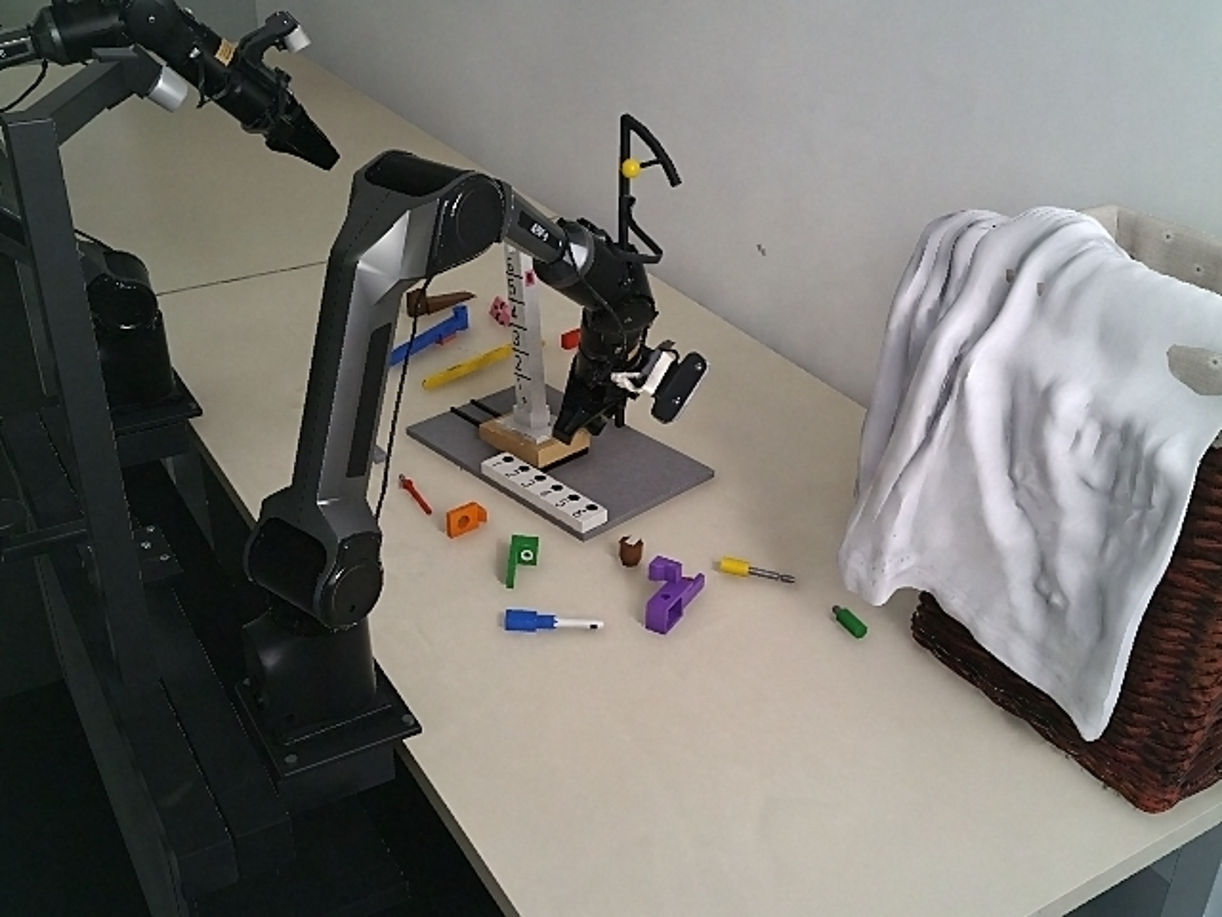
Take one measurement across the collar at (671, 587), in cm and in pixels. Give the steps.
Physical size ≈ 6.6 cm
Edges: (657, 632), (680, 563)
Size in pixels = √((680 − 657)² + (632 − 563)²) = 73 px
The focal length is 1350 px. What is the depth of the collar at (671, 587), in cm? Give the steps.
Distance = focal length × physical size ÷ size in pixels = 1350 × 6.6 ÷ 73 = 122.1 cm
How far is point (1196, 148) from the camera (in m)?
1.12
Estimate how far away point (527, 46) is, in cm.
210.4
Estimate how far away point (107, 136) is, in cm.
248.3
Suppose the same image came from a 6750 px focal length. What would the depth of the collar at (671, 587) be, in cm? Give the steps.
Distance = focal length × physical size ÷ size in pixels = 6750 × 6.6 ÷ 73 = 610.3 cm
